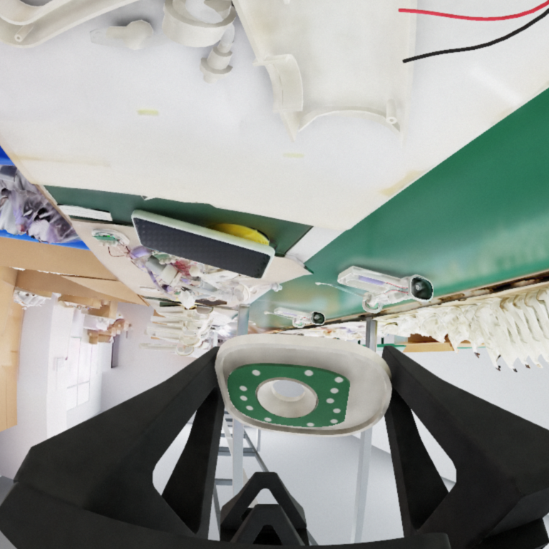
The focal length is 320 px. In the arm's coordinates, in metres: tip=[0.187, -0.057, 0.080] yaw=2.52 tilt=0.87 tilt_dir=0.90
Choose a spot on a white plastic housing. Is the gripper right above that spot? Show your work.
White plastic housing: pixel (358, 7)
Going straight down, the gripper lands at: (322, 87)
Gap right in the image ≈ 0.012 m
Gap up in the image ≈ 0.050 m
Image right, in the arm's axes = (cos(yaw), sin(yaw)) = (cos(2.52), sin(2.52)) = (-0.813, 0.582)
Image up, in the arm's axes = (-sin(yaw), cos(yaw)) = (-0.582, -0.813)
Move = gap right × image right + gap up × image up = 0.012 × (-0.813, 0.582) + 0.050 × (-0.582, -0.813) = (-0.039, -0.034) m
Goal = tip + move = (0.187, -0.057) + (-0.039, -0.034) = (0.148, -0.091) m
Length of the move = √((-0.039)² + (-0.034)²) = 0.052 m
Lined up (within 0.02 m)? 0.052 ≥ 0.02, so no
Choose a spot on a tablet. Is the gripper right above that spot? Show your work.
Tablet: pixel (170, 234)
Going straight down, the gripper lands at: (322, 87)
Gap right in the image ≈ -0.156 m
Gap up in the image ≈ -0.198 m
Image right, in the arm's axes = (cos(yaw), sin(yaw)) = (cos(2.52), sin(2.52)) = (-0.813, 0.582)
Image up, in the arm's axes = (-sin(yaw), cos(yaw)) = (-0.582, -0.813)
Move = gap right × image right + gap up × image up = -0.156 × (-0.813, 0.582) + (-0.198) × (-0.582, -0.813) = (0.242, 0.070) m
Goal = tip + move = (0.187, -0.057) + (0.242, 0.070) = (0.429, 0.013) m
Length of the move = √(0.242² + 0.070²) = 0.252 m
Lined up (within 0.02 m)? 0.252 ≥ 0.02, so no
